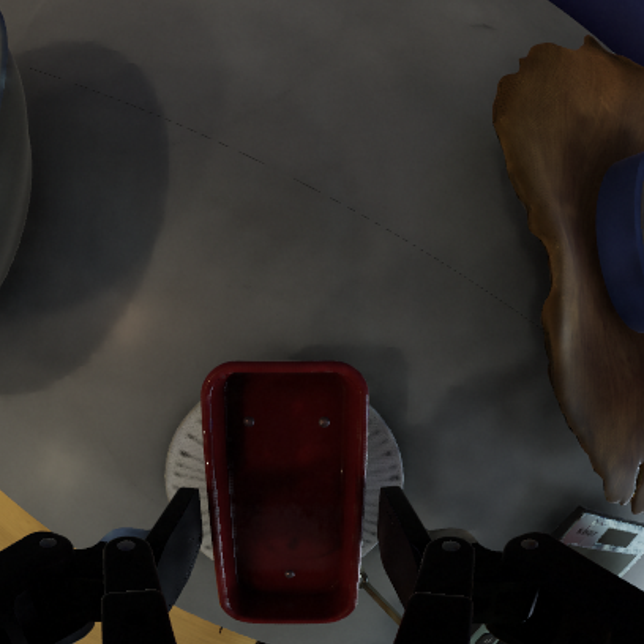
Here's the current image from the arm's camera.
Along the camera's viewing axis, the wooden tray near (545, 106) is 5 inches out.
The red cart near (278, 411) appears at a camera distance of 5 inches.
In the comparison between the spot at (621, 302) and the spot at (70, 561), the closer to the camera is the spot at (70, 561).
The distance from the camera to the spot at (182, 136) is 6 inches.
